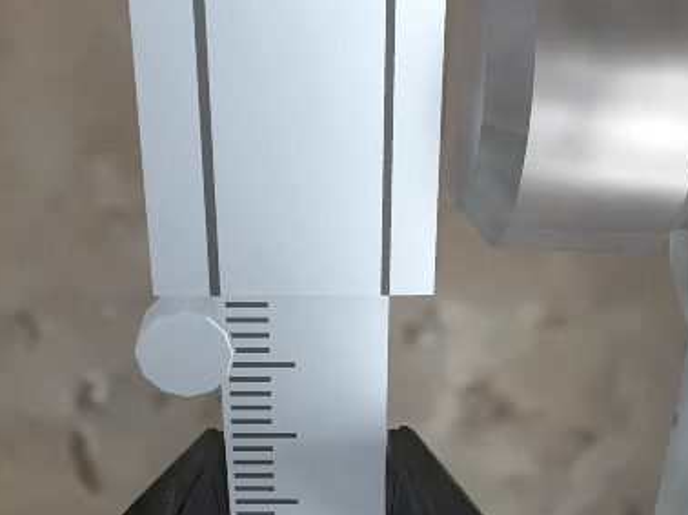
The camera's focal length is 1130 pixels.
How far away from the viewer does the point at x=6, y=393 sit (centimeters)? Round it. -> Maybe 16 cm.
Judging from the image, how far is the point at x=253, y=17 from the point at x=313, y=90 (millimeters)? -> It's about 10 mm.
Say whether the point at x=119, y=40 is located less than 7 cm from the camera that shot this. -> No.
